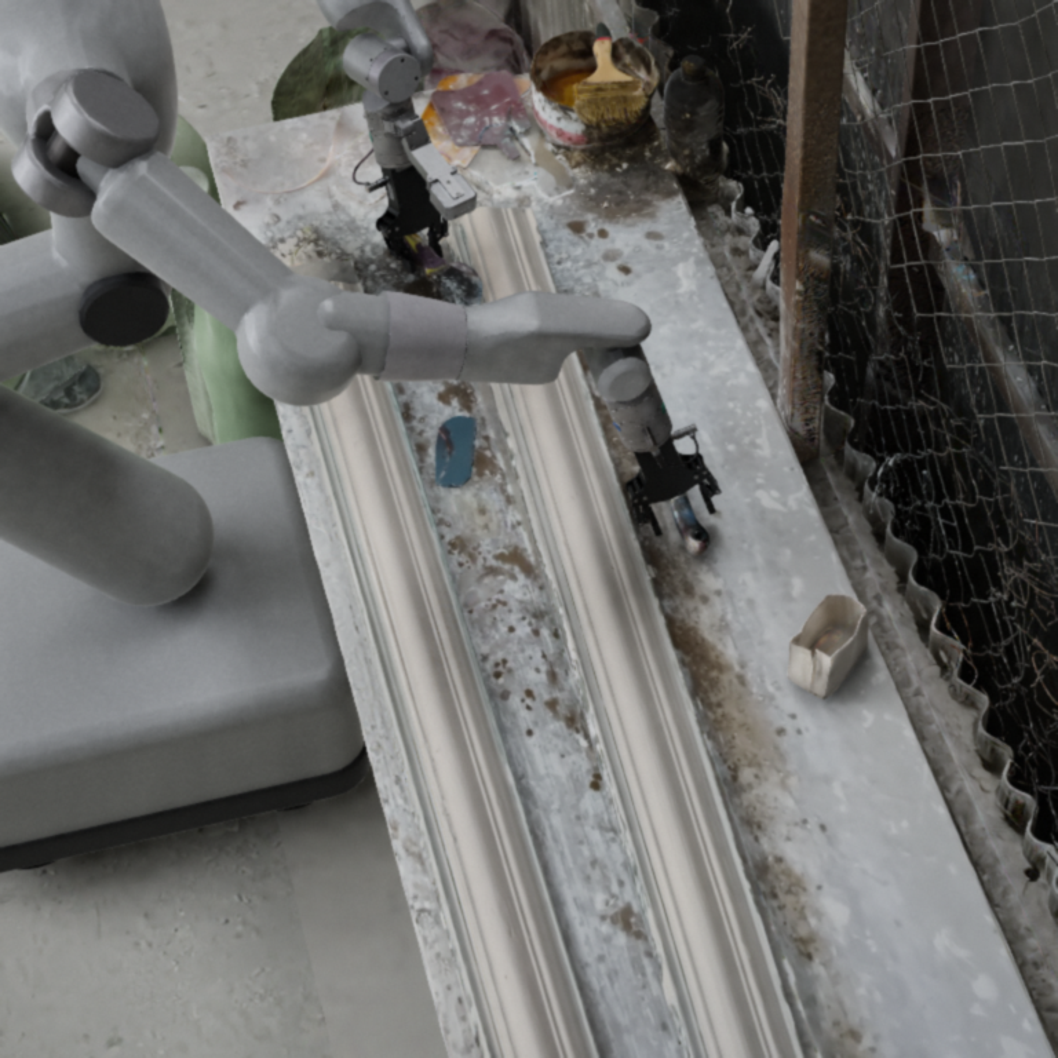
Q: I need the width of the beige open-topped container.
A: 0.11m.
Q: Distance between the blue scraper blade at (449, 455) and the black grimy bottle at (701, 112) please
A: 0.57m.
